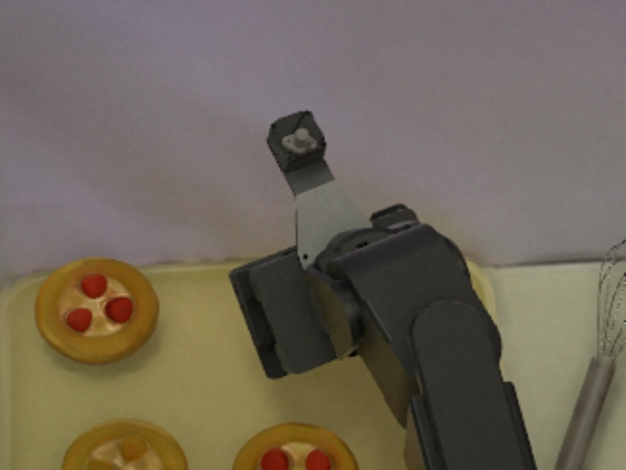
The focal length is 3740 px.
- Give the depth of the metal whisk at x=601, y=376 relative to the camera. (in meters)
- 2.2 metres
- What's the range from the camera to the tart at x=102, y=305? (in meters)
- 2.2 metres
